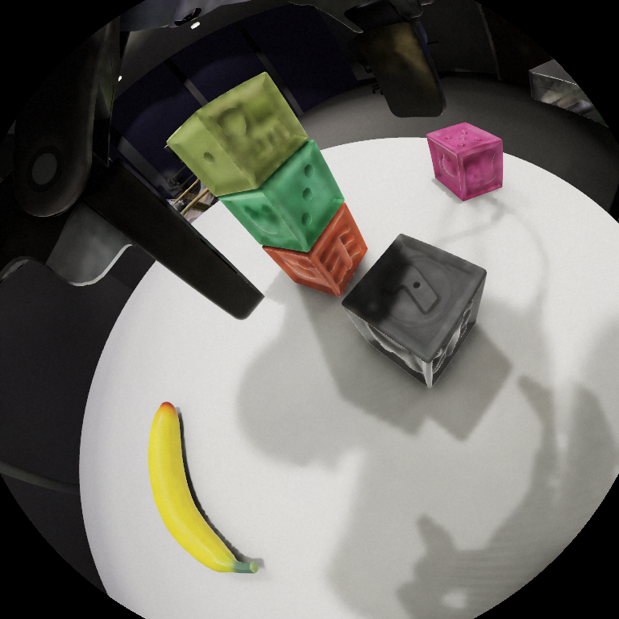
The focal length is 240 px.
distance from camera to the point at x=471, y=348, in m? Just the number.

0.124

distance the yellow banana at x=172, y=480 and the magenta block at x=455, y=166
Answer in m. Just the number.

0.364

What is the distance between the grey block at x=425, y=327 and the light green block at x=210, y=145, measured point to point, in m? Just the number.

0.137

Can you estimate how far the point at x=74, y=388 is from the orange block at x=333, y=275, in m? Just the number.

1.056

